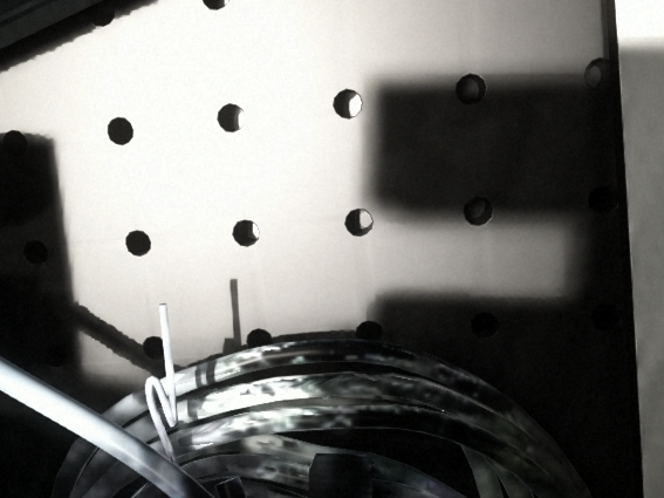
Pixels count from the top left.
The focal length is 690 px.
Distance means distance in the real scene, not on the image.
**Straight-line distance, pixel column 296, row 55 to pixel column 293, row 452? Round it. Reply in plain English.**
Just about 9 centimetres.

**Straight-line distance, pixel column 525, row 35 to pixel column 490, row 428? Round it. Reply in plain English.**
Just about 8 centimetres.

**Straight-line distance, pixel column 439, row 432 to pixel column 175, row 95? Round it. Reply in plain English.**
Just about 9 centimetres.

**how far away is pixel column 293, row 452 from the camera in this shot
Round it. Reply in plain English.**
Its depth is about 15 centimetres.

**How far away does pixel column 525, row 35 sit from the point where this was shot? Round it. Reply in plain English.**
Somewhere near 14 centimetres.

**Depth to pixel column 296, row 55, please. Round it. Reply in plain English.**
Roughly 15 centimetres.

